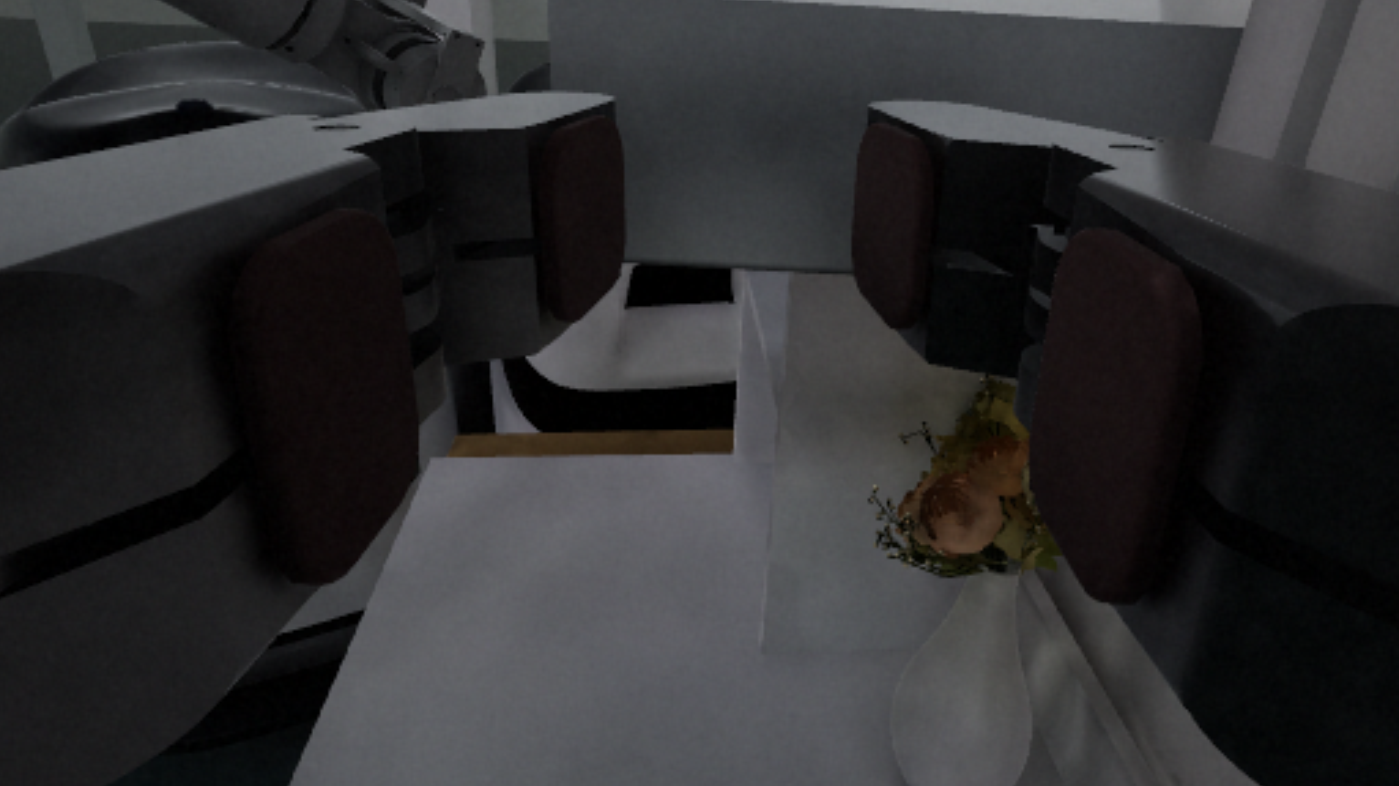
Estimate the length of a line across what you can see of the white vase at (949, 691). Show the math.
Real size ≈ 9.6 cm
Edges: (895, 694), (1026, 687)
Size in pixels = √((1026 − 895)² + (694 − 687)²) = 131 px
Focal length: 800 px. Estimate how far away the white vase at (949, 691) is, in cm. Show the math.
Depth = focal length × real size / size in pixels = 800 × 9.6 / 131 = 58.6 cm
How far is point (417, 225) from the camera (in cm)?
9.8
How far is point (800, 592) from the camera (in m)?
0.698
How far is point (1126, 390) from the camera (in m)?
0.062
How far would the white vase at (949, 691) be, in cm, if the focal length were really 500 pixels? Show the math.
Depth = focal length × real size / size in pixels = 500 × 9.6 / 131 = 36.6 cm
